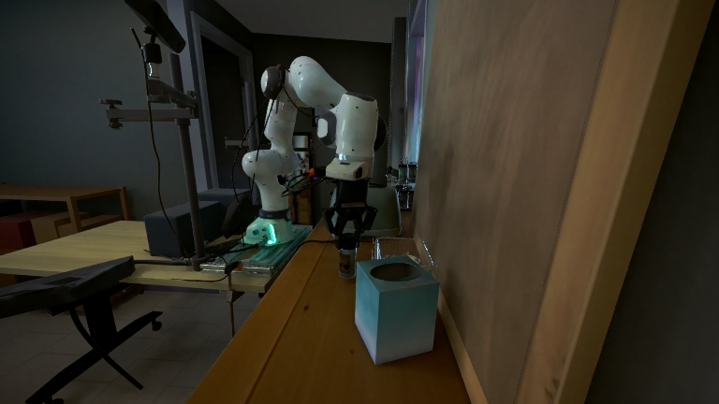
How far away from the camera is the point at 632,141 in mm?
171

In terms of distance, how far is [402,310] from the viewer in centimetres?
43.0

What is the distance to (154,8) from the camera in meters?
0.40

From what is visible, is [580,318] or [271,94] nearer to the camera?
[580,318]

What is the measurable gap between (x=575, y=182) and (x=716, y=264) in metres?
0.11

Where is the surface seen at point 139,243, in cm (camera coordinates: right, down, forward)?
(-103.7, 19.7, 128.4)

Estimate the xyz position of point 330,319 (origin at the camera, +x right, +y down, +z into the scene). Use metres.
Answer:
(-0.059, 0.236, 0.545)

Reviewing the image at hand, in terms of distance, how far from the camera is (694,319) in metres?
0.22

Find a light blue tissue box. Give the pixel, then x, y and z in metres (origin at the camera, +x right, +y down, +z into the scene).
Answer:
(397,311), at (0.060, 0.173, 0.427)

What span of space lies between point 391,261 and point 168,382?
5.333 feet

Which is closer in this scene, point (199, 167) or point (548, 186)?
point (548, 186)

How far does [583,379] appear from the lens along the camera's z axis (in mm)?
208

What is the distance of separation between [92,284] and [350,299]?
34.08 inches

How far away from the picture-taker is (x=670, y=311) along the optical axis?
23.3 centimetres

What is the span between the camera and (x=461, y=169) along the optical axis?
0.51 metres

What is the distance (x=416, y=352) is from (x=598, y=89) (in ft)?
1.42

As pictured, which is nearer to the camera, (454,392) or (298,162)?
(454,392)

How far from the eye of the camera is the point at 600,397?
0.997 feet
